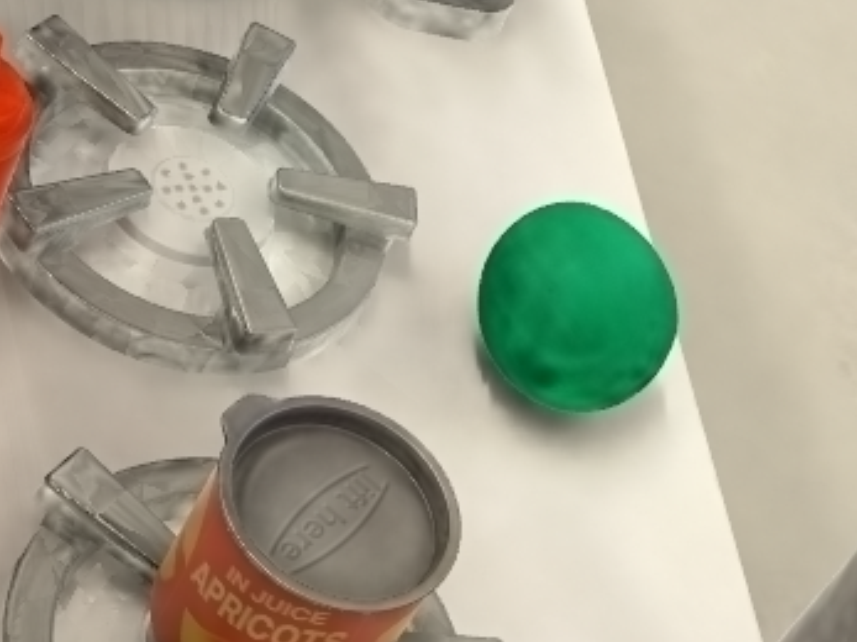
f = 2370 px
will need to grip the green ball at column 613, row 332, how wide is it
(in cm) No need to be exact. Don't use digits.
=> seven centimetres
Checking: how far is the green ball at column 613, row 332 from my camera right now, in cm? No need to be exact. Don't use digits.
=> seventy-four centimetres
